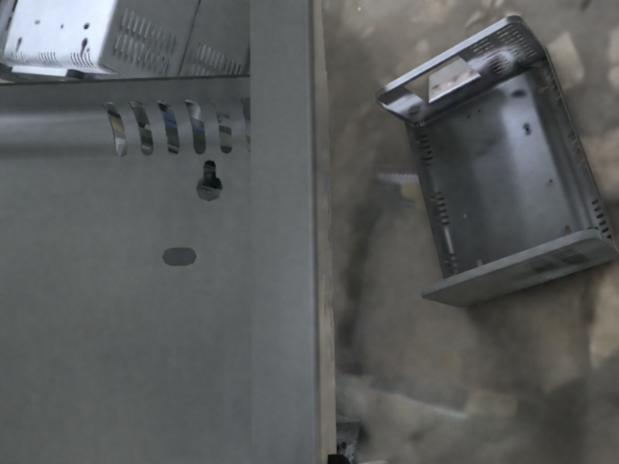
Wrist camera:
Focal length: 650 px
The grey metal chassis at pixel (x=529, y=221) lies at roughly 0.727 m from the camera.
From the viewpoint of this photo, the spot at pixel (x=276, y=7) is 0.091 m away.
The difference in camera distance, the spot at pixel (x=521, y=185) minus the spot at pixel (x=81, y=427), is 0.552 m.
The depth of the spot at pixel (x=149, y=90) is 0.180 m.
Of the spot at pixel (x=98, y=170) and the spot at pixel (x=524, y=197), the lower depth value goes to the spot at pixel (x=98, y=170).
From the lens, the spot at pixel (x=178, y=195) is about 0.199 m away.
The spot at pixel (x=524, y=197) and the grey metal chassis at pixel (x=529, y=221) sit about 0.030 m from each other.
